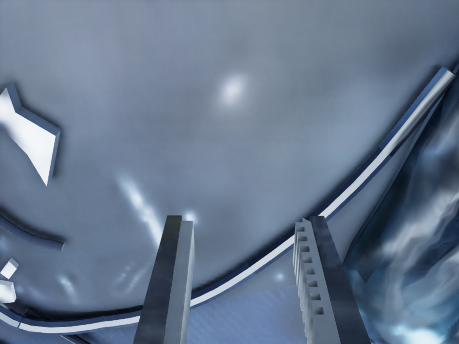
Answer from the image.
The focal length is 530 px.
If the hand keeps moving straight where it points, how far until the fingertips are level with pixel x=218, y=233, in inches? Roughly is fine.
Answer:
3 in
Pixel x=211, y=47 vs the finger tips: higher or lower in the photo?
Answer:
Higher
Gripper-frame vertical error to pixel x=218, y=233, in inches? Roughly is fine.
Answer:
Down by 2 in
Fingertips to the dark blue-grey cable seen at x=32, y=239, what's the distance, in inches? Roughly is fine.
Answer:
5 in
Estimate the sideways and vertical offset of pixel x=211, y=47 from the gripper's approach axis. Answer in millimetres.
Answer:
Left by 10 mm, up by 29 mm
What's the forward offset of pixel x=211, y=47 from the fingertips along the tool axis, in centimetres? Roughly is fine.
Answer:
8 cm
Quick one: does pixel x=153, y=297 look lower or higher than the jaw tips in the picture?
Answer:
Lower
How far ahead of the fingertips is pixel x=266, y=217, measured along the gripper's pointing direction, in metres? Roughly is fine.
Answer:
0.07 m
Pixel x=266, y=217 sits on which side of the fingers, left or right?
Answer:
Right
